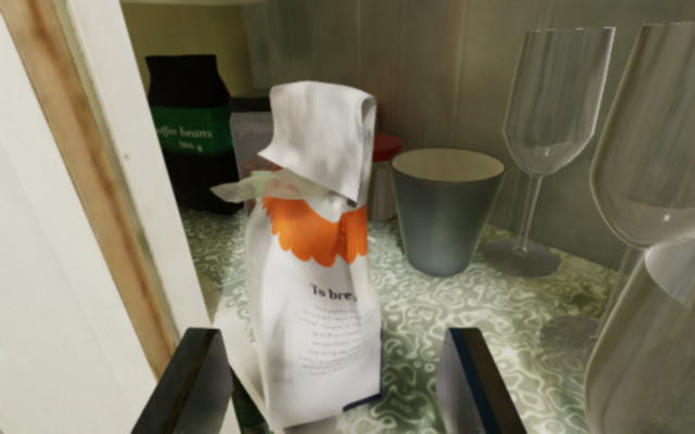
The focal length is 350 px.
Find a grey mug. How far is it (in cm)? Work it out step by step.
Pixel: (458, 178)
Endpoints: (448, 146), (448, 276)
Size in pixels = 276 − 146 = 130 px
Actual size ≈ 12.6 cm
Distance from the camera = focal length × actual size ÷ size in pixels = 350 × 12.6 ÷ 130 = 33.9 cm
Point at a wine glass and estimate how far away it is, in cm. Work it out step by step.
Pixel: (536, 118)
Endpoints: (515, 276), (570, 29)
Size in pixels = √((570 − 515)² + (276 − 29)²) = 253 px
Actual size ≈ 20.1 cm
Distance from the camera = focal length × actual size ÷ size in pixels = 350 × 20.1 ÷ 253 = 27.8 cm
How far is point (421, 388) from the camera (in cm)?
22.2
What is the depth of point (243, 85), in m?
0.727
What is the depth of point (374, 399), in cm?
21.5
